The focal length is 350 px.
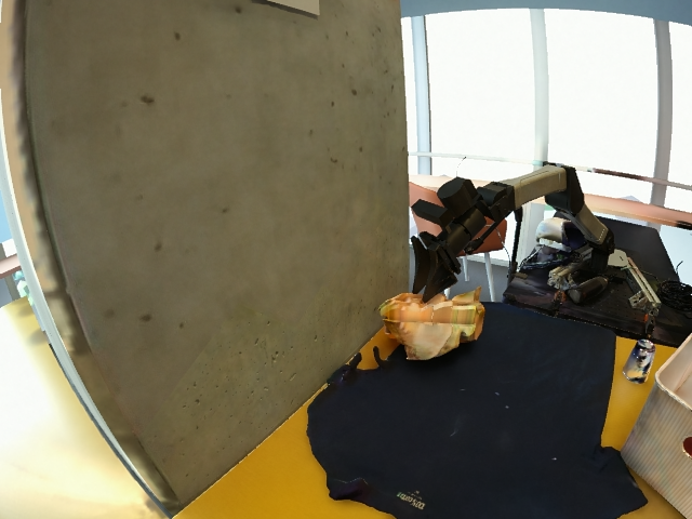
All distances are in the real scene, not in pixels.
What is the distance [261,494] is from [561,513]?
1.368 ft

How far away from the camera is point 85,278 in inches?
10.47

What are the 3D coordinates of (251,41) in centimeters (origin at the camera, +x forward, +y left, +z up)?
(37.0, 11.7, 26.9)

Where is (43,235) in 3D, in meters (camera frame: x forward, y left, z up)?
(0.228, 0.262, 0.021)

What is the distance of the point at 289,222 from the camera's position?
1.622ft

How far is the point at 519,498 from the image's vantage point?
36.3 cm

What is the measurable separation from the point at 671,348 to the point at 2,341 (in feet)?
6.190

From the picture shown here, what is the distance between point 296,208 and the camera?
503 mm

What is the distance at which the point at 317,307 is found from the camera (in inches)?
23.08

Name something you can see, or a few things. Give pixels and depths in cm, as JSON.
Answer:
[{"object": "black cable coil", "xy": [679, 291], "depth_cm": 76.4}, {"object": "peach cloth", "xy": [429, 329], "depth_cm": 61.6}, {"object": "metal cup", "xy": [637, 369], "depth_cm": 50.6}]

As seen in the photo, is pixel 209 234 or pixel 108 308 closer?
pixel 108 308

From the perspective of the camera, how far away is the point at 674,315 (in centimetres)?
68.6

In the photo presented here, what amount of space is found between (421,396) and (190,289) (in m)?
0.426

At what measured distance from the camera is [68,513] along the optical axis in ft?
1.060

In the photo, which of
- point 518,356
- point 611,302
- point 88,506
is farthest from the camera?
point 611,302

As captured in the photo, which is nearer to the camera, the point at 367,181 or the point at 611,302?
the point at 367,181

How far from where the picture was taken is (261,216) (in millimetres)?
447

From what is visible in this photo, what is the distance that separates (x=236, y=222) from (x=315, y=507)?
391mm
